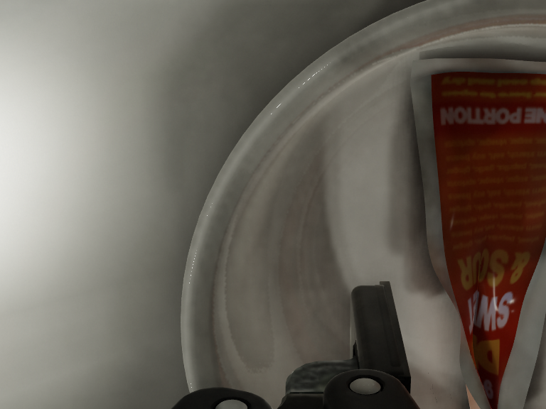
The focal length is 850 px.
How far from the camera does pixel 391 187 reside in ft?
0.604

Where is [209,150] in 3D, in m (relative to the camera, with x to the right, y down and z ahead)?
(-0.014, -0.012, 0.189)

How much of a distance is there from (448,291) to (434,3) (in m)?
0.072

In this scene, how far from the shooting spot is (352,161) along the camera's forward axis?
18.3 centimetres

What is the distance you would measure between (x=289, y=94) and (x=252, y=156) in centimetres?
1.2

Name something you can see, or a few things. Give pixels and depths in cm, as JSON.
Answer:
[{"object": "red orange sauce packet", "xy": [477, 208], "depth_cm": 17.8}]

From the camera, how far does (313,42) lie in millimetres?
181

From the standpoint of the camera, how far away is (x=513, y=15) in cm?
13.1

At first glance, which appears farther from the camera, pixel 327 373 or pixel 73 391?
pixel 73 391

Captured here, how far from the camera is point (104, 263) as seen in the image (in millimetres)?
199

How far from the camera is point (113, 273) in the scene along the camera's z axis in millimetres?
199

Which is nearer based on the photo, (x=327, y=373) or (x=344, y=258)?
(x=327, y=373)

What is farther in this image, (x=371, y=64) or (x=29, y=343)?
(x=29, y=343)

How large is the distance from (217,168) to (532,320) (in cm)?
7.6

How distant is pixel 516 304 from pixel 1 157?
0.390 ft

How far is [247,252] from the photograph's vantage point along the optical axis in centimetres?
16.7

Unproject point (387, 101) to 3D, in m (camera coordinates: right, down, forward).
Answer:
(0.024, -0.022, 0.178)

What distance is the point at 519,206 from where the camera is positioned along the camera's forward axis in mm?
178
